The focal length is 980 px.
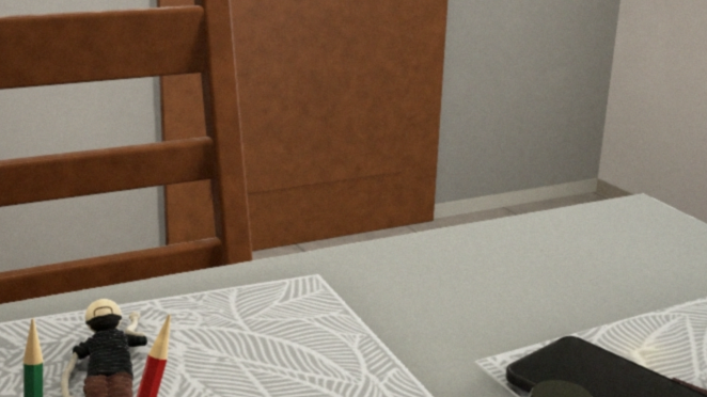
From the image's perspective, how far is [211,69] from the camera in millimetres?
1025

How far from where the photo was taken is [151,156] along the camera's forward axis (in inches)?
39.92

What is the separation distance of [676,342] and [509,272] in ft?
0.494

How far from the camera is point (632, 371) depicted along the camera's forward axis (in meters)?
0.633

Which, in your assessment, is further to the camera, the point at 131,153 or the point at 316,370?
the point at 131,153

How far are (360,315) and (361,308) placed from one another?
0.010 m

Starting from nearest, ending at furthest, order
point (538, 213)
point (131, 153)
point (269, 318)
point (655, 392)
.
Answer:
point (655, 392), point (269, 318), point (538, 213), point (131, 153)

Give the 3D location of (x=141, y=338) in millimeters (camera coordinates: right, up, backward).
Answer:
(-141, -93, -646)

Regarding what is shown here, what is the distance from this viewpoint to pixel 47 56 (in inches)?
37.59

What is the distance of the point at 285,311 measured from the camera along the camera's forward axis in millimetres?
720

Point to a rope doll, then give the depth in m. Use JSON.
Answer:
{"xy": [104, 317], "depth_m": 0.647}

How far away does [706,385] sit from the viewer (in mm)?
642

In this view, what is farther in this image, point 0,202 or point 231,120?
point 231,120

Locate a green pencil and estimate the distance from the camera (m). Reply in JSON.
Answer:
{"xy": [31, 388], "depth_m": 0.344}

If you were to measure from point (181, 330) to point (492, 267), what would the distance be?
0.269m

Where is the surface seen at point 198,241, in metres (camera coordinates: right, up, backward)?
(-0.169, -0.047, -1.060)

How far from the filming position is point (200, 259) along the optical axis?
3.463 feet

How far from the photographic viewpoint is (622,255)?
2.762 ft

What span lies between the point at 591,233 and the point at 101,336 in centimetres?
45.8
